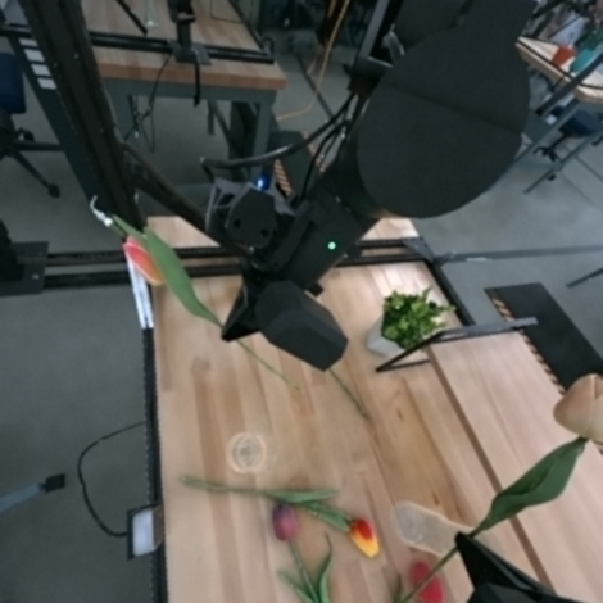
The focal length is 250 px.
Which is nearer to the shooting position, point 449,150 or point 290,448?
point 449,150

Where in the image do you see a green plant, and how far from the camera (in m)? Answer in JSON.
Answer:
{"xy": [398, 312], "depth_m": 0.495}

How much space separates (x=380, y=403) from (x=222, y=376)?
314 millimetres

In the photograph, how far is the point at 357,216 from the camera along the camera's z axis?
188mm

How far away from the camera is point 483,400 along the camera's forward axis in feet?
1.299

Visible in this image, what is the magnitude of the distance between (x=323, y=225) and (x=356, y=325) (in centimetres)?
42.7

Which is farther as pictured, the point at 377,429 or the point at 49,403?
the point at 49,403

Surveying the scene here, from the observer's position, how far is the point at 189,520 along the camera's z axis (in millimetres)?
296

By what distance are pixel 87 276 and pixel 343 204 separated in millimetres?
503

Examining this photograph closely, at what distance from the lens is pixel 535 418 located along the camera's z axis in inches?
16.08

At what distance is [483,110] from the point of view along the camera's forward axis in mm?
109

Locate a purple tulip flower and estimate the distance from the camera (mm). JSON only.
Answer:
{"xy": [281, 527], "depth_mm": 306}

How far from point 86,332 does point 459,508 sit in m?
1.505

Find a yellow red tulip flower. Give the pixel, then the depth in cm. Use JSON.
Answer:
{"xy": [370, 548], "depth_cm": 33.9}

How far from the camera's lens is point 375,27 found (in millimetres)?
156

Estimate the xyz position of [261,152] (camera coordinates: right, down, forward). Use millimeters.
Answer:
(-243, -769, 1404)

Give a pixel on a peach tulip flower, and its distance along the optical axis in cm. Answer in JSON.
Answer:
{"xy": [594, 402], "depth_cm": 19.9}

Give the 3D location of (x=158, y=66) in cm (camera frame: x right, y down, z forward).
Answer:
(-54.7, -85.7, 95.4)

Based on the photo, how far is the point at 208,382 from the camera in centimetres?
40.8

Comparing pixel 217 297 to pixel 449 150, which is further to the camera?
pixel 217 297

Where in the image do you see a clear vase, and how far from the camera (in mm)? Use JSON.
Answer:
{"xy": [255, 457], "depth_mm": 364}

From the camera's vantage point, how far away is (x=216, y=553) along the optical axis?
0.287m
